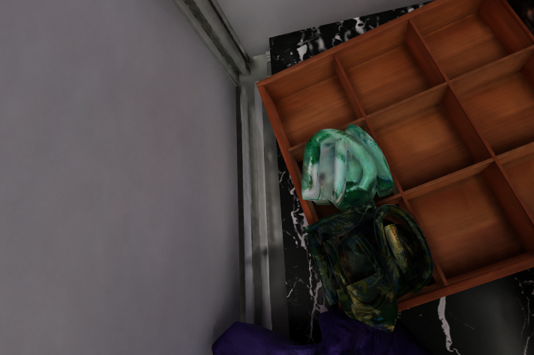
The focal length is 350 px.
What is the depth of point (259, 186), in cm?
43.0
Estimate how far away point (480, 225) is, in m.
0.330
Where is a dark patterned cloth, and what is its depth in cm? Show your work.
Pixel: (369, 246)
Endpoints: (355, 205), (395, 324)
Apparent size = sqrt((395 - 355)^2 + (324 - 205)^2) = 126 px
Actual size ≈ 10.0 cm
Distance from the camera = focal length * actual size / apparent size = 350 * 10.0 / 126 = 27.8 cm
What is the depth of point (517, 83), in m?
0.356
